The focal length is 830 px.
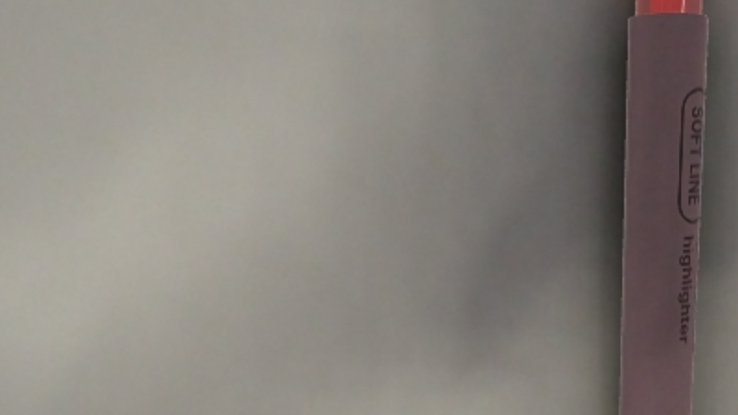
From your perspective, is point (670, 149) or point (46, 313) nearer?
point (670, 149)

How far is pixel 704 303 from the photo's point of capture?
0.130 metres

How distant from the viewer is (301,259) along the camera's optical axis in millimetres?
136

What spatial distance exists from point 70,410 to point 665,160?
0.335ft

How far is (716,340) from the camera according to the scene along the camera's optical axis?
0.130m

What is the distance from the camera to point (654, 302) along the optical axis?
0.119 m

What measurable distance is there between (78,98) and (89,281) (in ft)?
0.094

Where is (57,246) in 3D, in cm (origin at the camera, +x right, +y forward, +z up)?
(-4.8, 14.0, -0.6)

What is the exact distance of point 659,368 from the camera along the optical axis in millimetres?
120

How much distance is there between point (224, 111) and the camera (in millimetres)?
135

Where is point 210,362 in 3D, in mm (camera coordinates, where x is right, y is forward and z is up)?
(-25, 139, -25)

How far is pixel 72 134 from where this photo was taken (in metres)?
0.138

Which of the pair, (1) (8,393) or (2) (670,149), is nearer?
(2) (670,149)

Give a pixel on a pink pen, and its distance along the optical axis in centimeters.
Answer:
[676, 28], 11.4 centimeters

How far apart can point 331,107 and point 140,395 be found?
56 mm

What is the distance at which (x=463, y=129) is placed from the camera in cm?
13.1

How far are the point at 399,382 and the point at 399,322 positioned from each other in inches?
0.40
